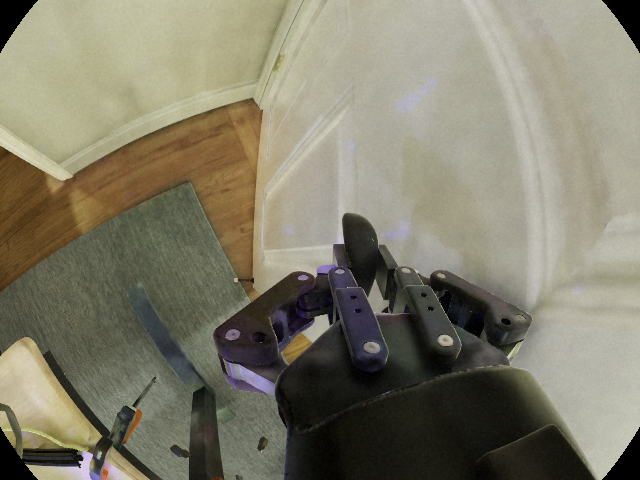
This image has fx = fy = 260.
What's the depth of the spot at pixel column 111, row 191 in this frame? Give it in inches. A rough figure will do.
32 in
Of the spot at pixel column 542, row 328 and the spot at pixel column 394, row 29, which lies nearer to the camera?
The spot at pixel column 542, row 328
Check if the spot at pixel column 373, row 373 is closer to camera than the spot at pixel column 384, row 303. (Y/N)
Y
